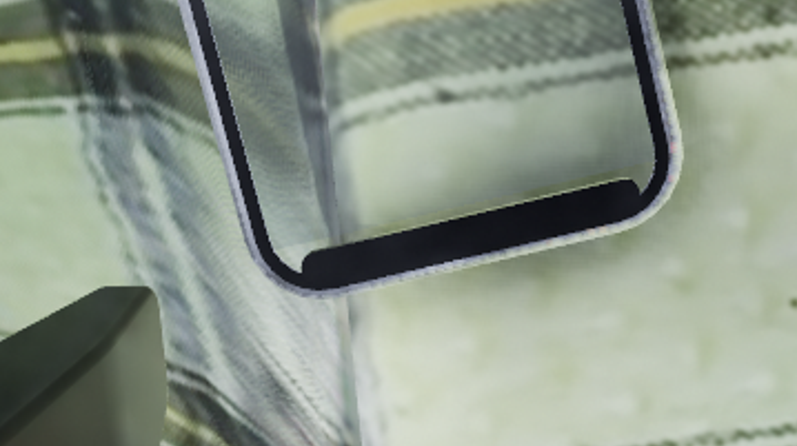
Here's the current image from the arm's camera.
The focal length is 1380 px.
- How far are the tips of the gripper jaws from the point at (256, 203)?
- Measured from the fingertips, the point at (256, 203) is 61 millimeters away.
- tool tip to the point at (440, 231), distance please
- Straight-line range from the fingertips to the point at (440, 231): 52 millimeters.
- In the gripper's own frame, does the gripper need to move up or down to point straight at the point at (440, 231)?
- In the gripper frame, the vertical direction toward the point at (440, 231) is down.
